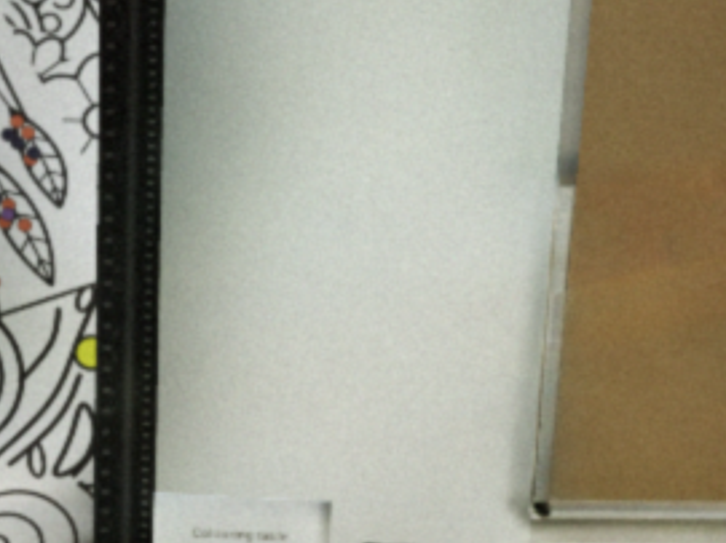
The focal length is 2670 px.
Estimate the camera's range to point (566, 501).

It's about 286 cm away.

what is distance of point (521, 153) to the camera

Roughly 272 cm from the viewpoint.

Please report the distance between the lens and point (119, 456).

278 cm.

